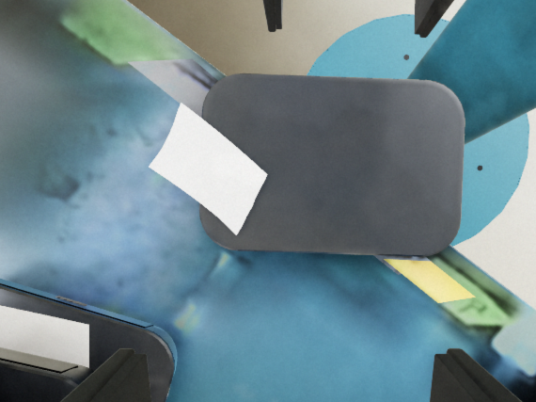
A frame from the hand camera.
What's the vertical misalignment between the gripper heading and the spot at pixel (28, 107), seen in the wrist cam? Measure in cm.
up 10.2 cm
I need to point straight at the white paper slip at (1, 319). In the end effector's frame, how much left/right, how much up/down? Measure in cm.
left 17.8 cm and down 3.3 cm
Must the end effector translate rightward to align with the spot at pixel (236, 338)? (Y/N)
N
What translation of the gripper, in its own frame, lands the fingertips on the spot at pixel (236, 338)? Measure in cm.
left 3.8 cm, down 6.0 cm and forward 13.4 cm
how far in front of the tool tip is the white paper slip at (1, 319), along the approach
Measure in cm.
around 10.8 cm
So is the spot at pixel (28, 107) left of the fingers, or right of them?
left
